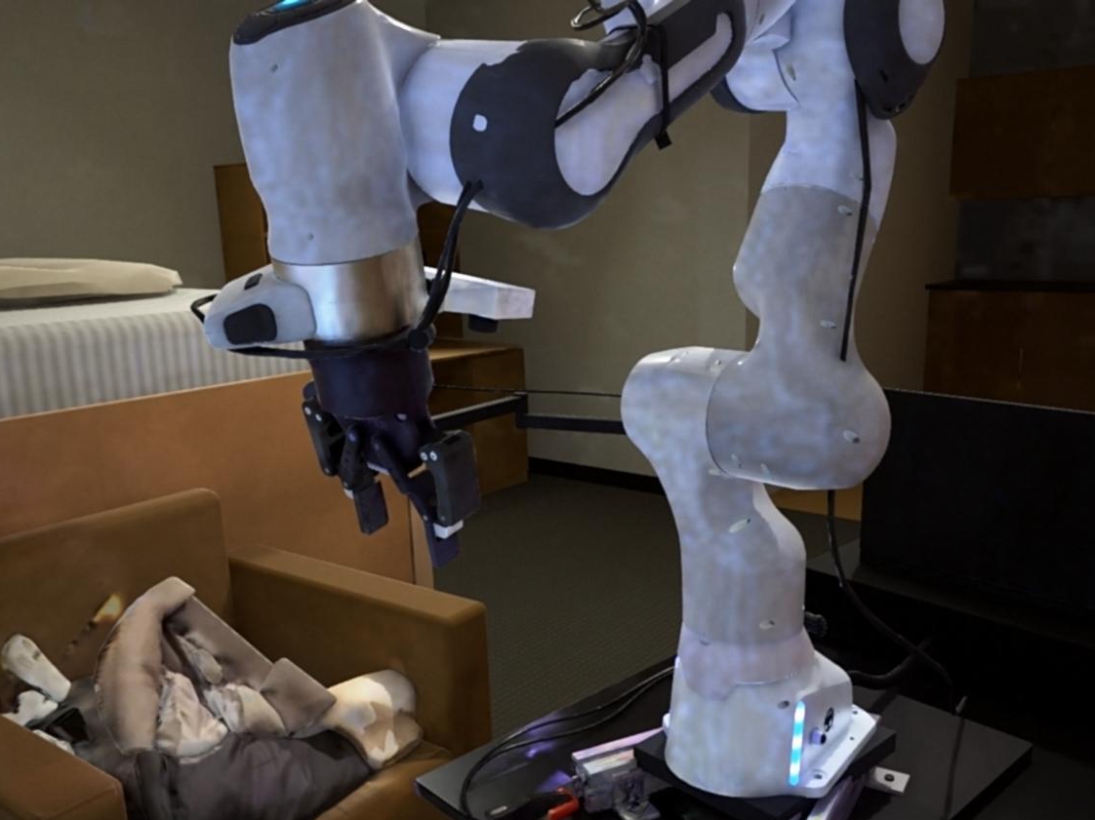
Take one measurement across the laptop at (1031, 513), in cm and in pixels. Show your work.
Real span ~ 25.5 cm
Opposite edges: (1020, 606), (1044, 406)
Apparent span = sqrt((1044 - 1020)**2 + (606 - 406)**2) = 201 px
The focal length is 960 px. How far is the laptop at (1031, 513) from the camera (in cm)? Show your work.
Depth = focal length * real span / apparent span = 960 * 25.5 / 201 = 121.8 cm
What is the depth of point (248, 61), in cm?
49.5
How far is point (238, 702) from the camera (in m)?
1.478
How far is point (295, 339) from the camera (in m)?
0.563
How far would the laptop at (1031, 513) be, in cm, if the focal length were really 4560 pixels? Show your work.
Depth = focal length * real span / apparent span = 4560 * 25.5 / 201 = 578.5 cm
